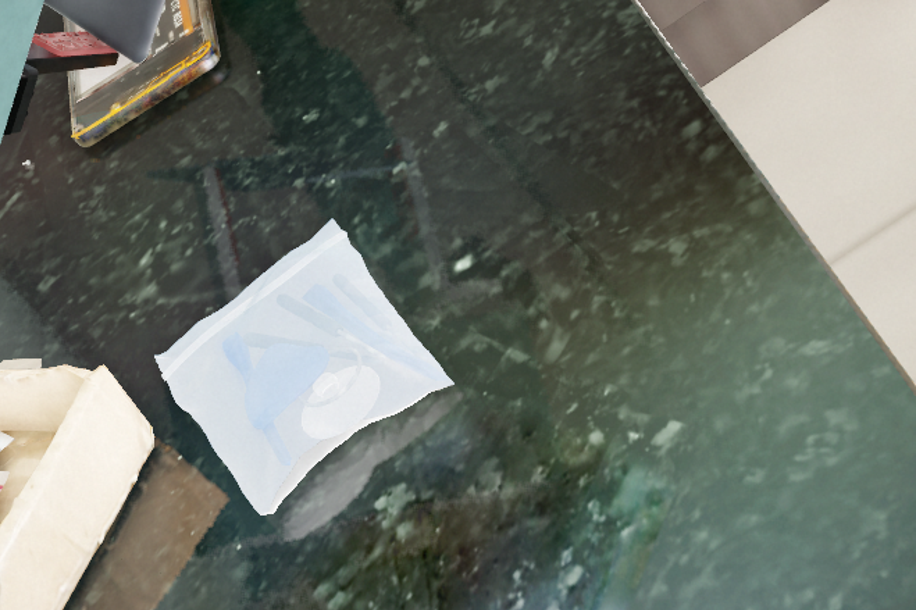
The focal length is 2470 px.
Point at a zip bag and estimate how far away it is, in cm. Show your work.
Position in the image: (309, 395)
Endpoints: (207, 434), (390, 303)
Apparent span = sqrt((390 - 207)^2 + (434 - 303)^2) = 225 px
Real span ≈ 7.5 cm
Distance from the camera = focal length * real span / apparent span = 2470 * 7.5 / 225 = 82.3 cm
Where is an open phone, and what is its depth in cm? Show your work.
Position in the image: (171, 70)
Endpoints: (71, 110), (213, 18)
Apparent span = sqrt((213 - 71)^2 + (110 - 18)^2) = 169 px
Real span ≈ 7.2 cm
Distance from the camera = focal length * real span / apparent span = 2470 * 7.2 / 169 = 105.2 cm
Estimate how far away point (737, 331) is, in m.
0.72
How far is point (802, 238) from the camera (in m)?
0.73
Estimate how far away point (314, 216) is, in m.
0.89
